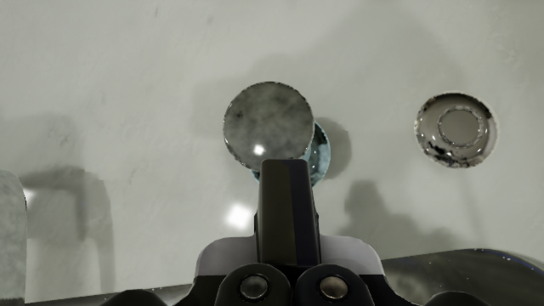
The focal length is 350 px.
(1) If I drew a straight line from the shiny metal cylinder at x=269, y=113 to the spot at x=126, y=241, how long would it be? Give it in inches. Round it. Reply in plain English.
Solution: The spot at x=126, y=241 lies at a distance from the shiny metal cylinder at x=269, y=113 of about 6 inches.
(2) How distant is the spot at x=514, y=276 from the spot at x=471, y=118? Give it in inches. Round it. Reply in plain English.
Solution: As the crow flies, the spot at x=471, y=118 to the spot at x=514, y=276 is 5 inches.
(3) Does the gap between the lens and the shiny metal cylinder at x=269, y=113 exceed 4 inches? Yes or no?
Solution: yes
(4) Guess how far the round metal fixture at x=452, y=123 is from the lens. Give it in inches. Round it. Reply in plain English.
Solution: In this image, the depth of the round metal fixture at x=452, y=123 is roughly 8 inches.
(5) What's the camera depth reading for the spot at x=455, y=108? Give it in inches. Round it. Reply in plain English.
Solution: In camera coordinates, the spot at x=455, y=108 has a depth of 8 inches.
